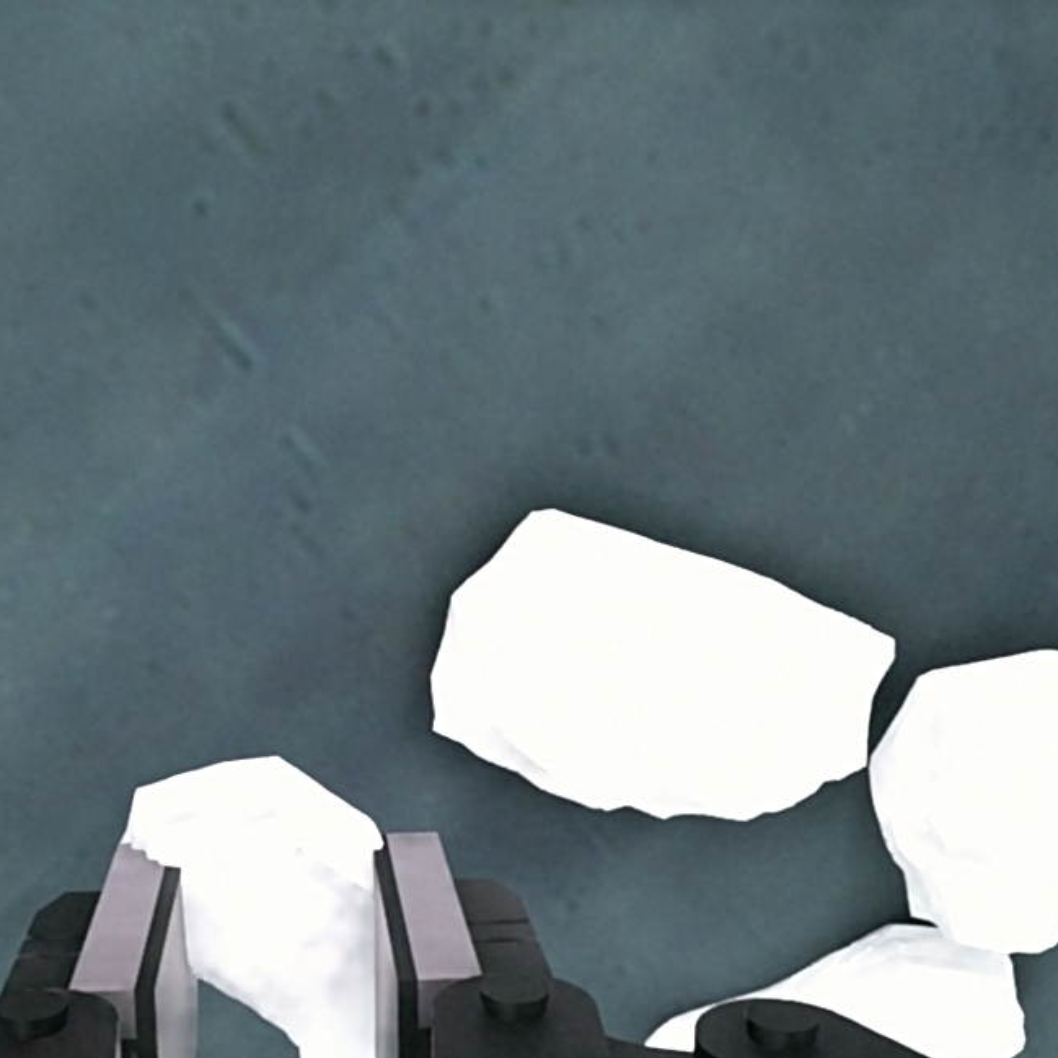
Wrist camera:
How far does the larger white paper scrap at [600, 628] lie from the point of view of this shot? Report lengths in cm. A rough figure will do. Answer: ~18 centimeters
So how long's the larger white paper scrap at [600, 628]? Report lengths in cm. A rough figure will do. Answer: ~5 centimeters
